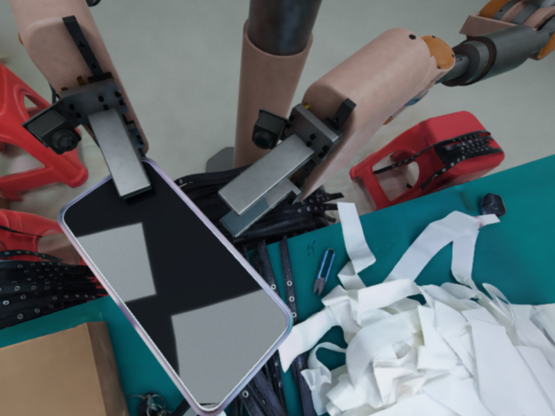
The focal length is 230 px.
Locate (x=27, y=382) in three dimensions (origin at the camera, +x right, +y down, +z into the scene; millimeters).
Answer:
(-269, 188, 200)

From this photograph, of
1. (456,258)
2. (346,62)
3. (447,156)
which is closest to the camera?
(346,62)

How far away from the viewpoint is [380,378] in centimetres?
36.8

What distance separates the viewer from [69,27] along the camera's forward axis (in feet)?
0.408

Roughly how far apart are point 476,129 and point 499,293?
0.872 metres

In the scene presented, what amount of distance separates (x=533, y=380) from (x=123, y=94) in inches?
25.73

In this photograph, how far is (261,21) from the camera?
1.738 ft

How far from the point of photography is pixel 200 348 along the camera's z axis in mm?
134

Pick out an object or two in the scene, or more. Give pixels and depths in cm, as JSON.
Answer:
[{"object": "phone", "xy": [218, 337], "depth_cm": 13.9}, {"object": "black eyelet straps", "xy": [464, 152], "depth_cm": 106.5}]

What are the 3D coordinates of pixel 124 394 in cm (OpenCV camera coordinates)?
(-26.5, 32.1, 34.6)

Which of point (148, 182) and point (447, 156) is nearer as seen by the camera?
point (148, 182)

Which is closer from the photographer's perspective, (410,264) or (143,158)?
(143,158)

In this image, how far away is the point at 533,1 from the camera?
1.520 ft

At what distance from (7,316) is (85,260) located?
59.7 cm

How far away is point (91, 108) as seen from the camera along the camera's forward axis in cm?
15.9

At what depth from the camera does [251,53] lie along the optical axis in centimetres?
58.9

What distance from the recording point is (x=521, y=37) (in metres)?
0.385

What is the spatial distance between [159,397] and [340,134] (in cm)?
48.2
